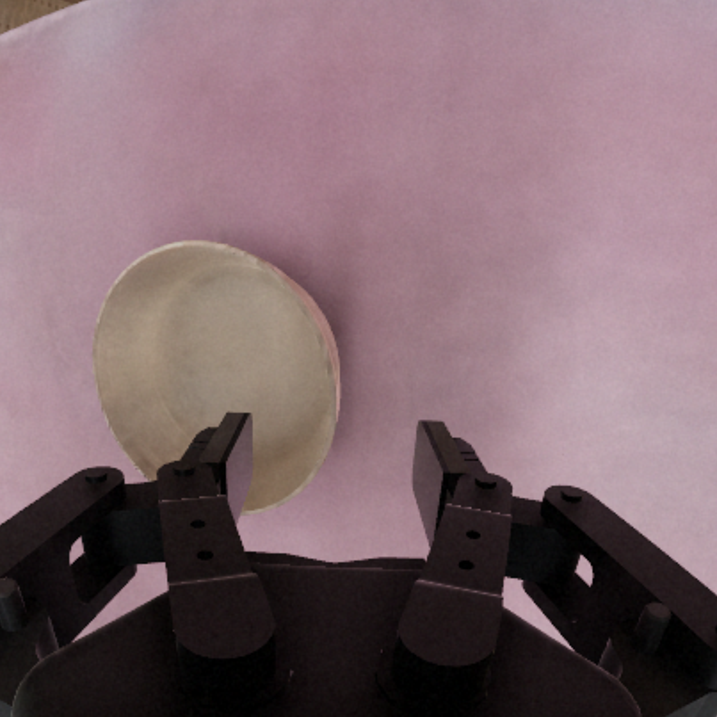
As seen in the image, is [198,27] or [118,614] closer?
[198,27]

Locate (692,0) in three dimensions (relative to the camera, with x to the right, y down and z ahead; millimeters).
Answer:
(145, -157, 170)

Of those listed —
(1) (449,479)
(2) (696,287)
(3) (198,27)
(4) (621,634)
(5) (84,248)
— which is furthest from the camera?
(5) (84,248)

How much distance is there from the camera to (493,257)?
0.222 meters

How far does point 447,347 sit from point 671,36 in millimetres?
174

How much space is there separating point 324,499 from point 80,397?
16.3 cm

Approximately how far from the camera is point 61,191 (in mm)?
274

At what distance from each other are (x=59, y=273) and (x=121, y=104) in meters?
0.106

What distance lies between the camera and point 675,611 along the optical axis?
7.0 cm

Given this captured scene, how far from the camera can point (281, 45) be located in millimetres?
223

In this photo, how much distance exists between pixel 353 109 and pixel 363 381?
0.124 metres

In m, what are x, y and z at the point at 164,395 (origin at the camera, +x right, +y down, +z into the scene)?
(-0.095, 0.018, 0.255)

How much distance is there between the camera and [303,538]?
280 millimetres

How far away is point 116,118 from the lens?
25.4 centimetres

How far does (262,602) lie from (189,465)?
5.5 centimetres

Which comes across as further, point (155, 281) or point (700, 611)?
point (155, 281)

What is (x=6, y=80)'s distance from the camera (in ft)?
0.880

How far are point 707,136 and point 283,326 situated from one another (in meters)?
0.208

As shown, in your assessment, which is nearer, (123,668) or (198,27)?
(123,668)

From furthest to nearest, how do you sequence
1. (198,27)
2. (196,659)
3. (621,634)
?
(198,27)
(621,634)
(196,659)

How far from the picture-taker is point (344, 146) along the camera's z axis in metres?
0.228

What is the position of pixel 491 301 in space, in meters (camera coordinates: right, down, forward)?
(0.057, -0.025, 0.227)

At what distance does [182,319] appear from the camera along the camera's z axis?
0.833ft
